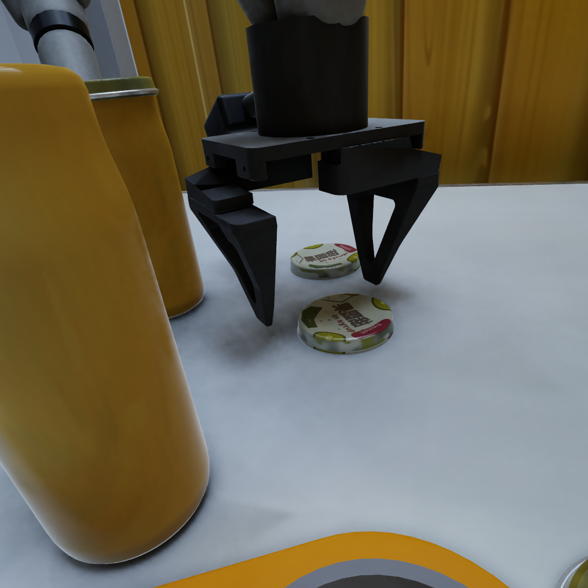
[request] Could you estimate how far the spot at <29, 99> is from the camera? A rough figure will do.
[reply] 8 centimeters, roughly.
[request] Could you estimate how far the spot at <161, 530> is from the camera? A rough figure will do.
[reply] 13 centimeters, roughly.
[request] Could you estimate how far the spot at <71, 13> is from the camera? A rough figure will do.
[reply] 48 centimeters, roughly.
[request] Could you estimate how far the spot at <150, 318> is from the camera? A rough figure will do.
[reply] 11 centimeters, roughly.
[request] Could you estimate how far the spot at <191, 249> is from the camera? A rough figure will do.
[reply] 27 centimeters, roughly.
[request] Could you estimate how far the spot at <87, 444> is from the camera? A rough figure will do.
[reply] 10 centimeters, roughly.
